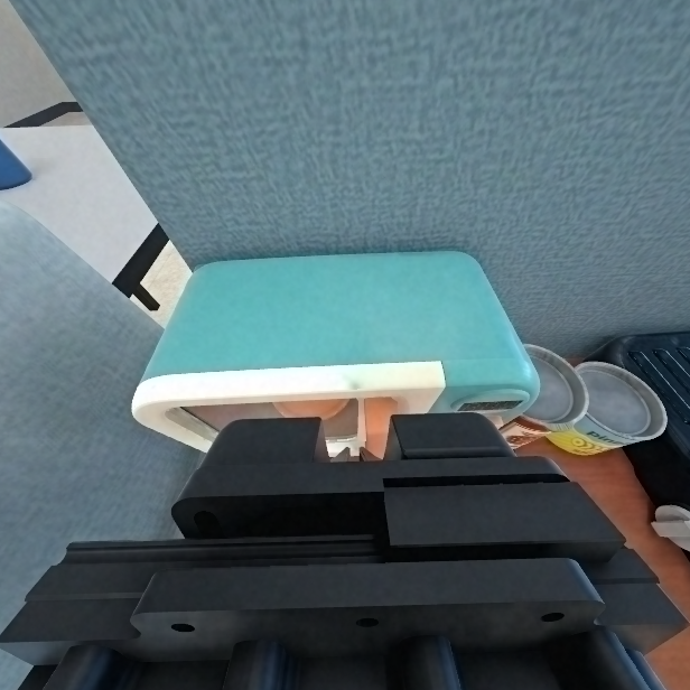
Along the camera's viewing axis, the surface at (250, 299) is 14.4 cm out.
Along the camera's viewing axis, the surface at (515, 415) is 15.0 cm out.
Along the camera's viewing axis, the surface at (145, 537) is 21.1 cm out.
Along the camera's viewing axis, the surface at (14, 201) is 48.3 cm out.
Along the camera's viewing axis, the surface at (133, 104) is 11.5 cm out.
